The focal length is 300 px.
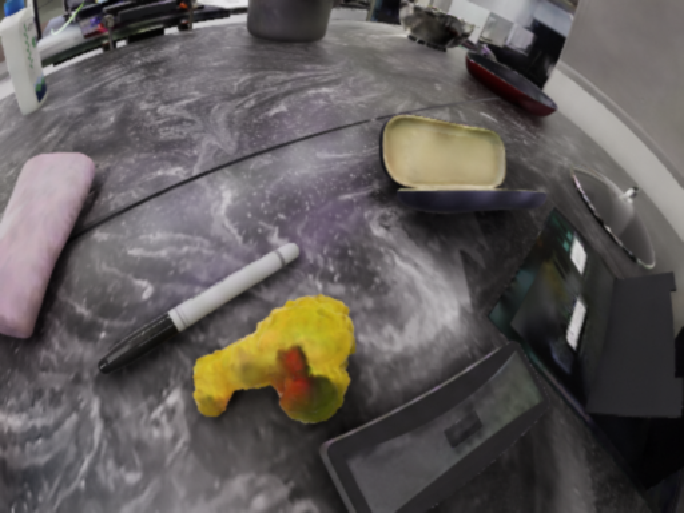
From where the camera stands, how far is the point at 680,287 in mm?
338

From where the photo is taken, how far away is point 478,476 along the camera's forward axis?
5.00 inches

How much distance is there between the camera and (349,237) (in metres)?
0.207

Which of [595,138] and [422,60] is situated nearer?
[422,60]

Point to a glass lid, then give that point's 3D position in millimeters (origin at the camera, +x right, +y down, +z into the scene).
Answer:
[607, 210], at (399, -69, 328)

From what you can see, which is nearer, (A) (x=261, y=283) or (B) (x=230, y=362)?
(B) (x=230, y=362)

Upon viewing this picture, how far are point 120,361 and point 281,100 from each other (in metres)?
0.296

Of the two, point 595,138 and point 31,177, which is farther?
point 595,138

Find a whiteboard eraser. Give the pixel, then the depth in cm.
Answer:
(426, 436), 11.4 cm

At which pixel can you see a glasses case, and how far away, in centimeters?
(472, 175), 28.2 centimeters

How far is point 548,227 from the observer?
276 mm

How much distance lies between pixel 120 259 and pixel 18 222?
0.090 metres

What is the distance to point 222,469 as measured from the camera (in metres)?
0.109

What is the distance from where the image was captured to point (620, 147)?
61.8 centimetres

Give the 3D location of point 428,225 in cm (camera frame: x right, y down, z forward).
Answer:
(6.8, -2.5, 23.2)

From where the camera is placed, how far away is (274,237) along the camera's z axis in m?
0.193

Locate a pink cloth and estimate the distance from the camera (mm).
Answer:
(36, 197), 131 mm

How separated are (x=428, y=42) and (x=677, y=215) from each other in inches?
38.09

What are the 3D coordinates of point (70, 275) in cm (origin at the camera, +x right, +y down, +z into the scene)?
(-17.6, 1.3, 13.9)

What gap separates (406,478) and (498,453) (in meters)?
0.050

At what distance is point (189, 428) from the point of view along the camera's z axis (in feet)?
0.382
